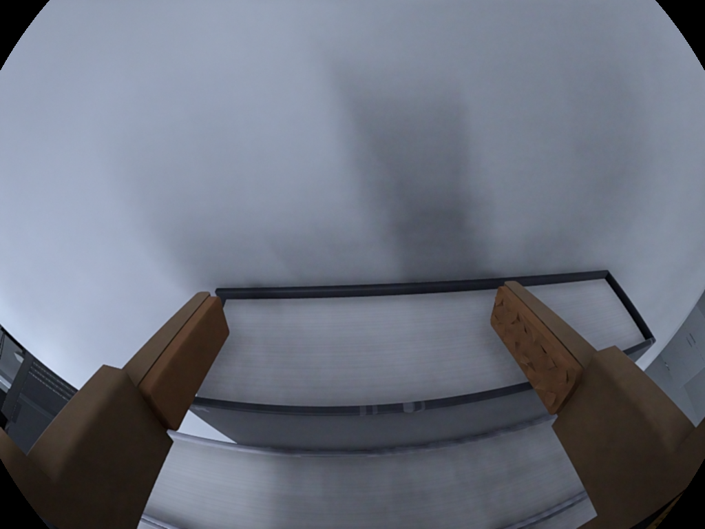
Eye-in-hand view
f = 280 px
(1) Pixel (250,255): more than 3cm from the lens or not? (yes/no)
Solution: yes
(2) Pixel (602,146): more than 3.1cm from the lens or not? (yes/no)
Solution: yes
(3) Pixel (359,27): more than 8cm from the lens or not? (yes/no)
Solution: no
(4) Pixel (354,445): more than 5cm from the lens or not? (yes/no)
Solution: yes
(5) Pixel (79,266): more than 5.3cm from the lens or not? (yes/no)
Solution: yes
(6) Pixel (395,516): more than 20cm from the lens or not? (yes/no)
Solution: no
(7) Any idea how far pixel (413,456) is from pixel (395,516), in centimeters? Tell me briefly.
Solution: The actual distance between pixel (413,456) and pixel (395,516) is close to 2.6cm.
